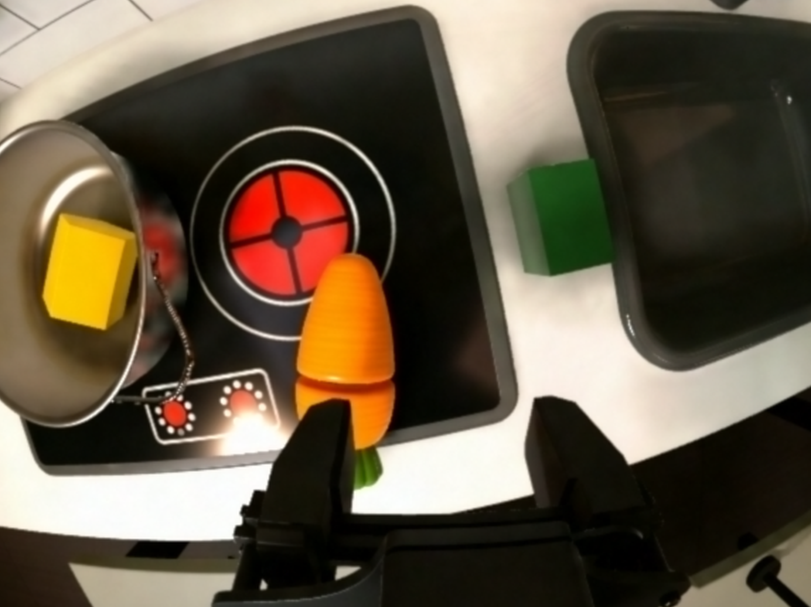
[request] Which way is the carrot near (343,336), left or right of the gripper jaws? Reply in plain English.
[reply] That's left.
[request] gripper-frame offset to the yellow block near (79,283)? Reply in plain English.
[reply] Move the gripper 14.1 centimeters left, 2.8 centimeters up and 3.5 centimeters forward.
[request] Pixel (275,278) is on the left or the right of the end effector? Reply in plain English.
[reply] Left, judging by the image.
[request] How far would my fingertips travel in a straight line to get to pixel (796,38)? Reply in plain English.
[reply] My estimate: 30.5 centimeters.
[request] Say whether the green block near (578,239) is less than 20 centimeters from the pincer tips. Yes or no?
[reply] Yes.
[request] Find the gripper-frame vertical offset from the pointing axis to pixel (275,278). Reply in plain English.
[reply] In the gripper's frame, the vertical correction needed to align with pixel (275,278) is 1.5 centimeters up.
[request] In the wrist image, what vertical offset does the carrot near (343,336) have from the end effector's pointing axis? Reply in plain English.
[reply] Looks like 1.1 centimeters up.
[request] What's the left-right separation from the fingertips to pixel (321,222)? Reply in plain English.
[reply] Looks like 4.6 centimeters left.
